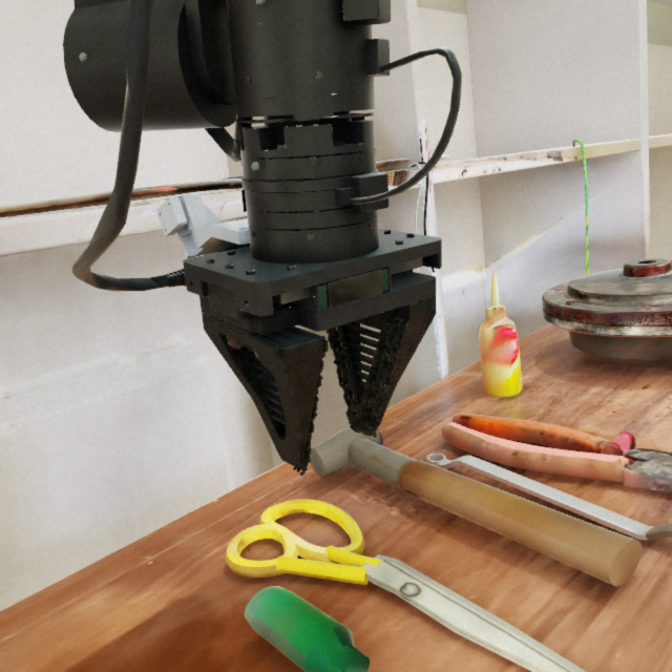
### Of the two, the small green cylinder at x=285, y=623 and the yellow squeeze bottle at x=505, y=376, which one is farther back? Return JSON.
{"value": "yellow squeeze bottle"}

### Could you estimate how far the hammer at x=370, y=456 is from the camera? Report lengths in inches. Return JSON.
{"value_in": 18.7}

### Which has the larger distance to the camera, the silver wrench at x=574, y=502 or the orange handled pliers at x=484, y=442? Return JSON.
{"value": "orange handled pliers"}

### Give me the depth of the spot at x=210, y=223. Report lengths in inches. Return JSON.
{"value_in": 13.5}

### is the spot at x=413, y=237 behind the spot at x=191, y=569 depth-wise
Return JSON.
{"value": false}

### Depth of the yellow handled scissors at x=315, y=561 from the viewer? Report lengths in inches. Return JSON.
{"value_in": 15.2}

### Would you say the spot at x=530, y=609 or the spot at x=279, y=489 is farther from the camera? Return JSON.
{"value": "spot at x=279, y=489"}

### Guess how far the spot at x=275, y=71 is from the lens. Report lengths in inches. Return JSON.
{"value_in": 9.6}

